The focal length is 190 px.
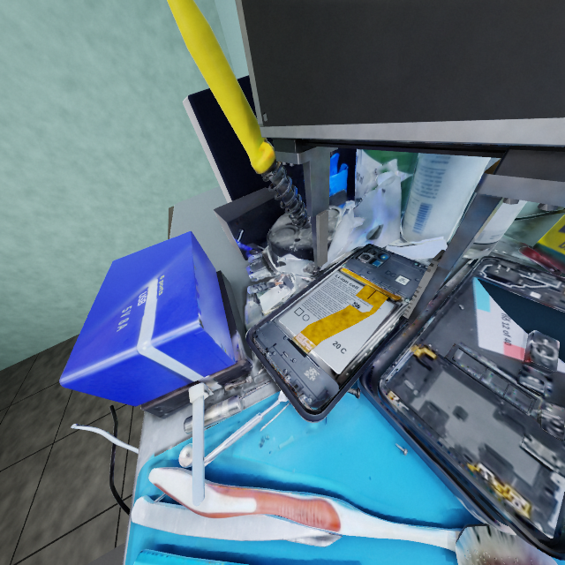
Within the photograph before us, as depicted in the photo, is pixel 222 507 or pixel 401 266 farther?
pixel 401 266

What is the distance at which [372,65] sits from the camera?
0.218ft

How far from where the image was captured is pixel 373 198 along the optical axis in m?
0.212

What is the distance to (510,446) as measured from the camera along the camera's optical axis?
91 mm

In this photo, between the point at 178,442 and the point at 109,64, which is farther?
the point at 109,64

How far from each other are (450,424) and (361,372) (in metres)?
0.047

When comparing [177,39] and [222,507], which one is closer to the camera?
[222,507]

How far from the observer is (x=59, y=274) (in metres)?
1.150

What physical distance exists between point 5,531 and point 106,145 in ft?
5.452

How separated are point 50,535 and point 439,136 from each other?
1496mm

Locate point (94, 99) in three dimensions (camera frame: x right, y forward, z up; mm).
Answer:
(-807, 817, 788)

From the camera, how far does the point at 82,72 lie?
30.16 inches

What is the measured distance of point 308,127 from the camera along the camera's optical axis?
0.099 metres

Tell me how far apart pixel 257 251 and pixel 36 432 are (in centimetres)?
165.2

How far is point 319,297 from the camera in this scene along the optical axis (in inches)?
6.90

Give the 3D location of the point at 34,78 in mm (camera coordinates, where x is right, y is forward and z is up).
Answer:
(-954, 731, 787)

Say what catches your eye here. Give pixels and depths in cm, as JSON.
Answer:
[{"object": "blue box", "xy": [142, 343], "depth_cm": 10.7}, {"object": "red white toothbrush", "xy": [477, 539], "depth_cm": 8.2}, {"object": "open black phone", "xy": [386, 282], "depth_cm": 17.4}, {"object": "disassembled black phone", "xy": [460, 406], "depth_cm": 10.4}]

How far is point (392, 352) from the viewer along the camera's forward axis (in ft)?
0.438
